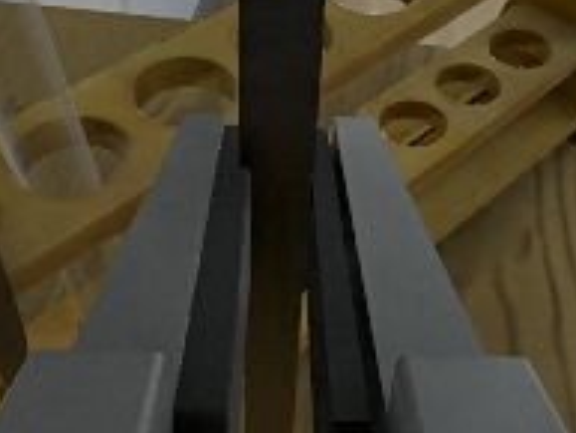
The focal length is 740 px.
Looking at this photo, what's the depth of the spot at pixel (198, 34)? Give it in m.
approx. 0.216 meters

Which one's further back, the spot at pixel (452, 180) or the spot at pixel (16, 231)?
the spot at pixel (452, 180)

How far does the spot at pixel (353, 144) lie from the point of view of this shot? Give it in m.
approx. 0.072 meters

